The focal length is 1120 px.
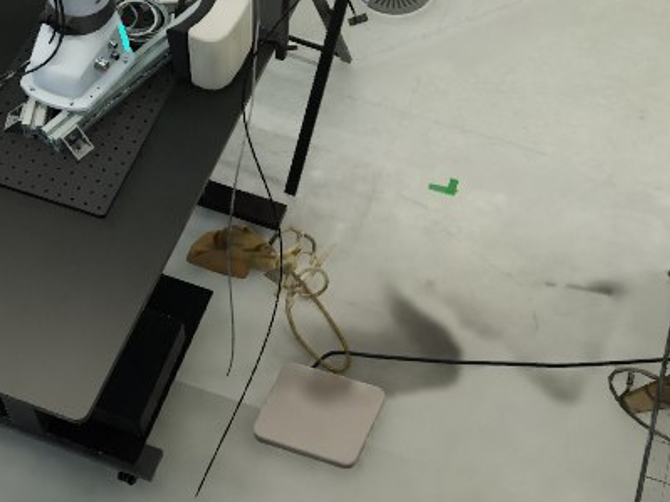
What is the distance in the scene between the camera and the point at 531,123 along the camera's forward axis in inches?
119.87

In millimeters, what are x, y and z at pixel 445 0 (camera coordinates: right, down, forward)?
(322, -728, 3272)

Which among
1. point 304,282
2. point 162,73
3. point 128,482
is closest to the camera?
point 162,73

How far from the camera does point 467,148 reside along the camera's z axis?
2.99m

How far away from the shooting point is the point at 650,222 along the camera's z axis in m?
2.89

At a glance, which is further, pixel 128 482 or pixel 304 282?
pixel 304 282

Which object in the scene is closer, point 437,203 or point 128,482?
point 128,482

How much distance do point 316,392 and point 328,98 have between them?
890 millimetres

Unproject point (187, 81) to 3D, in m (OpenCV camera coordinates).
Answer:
(-0.280, -0.322, 2.122)

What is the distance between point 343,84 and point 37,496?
4.470 feet

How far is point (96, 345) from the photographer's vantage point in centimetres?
182.8

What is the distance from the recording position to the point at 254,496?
2461mm

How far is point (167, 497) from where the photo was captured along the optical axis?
8.039 ft

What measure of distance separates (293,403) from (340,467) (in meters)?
0.18

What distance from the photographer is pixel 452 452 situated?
2.54 metres

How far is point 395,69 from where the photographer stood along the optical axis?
3125 millimetres

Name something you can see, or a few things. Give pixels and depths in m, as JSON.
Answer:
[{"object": "cream-white curved block", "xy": [222, 52], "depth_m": 2.030}]

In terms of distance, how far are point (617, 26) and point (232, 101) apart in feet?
5.13
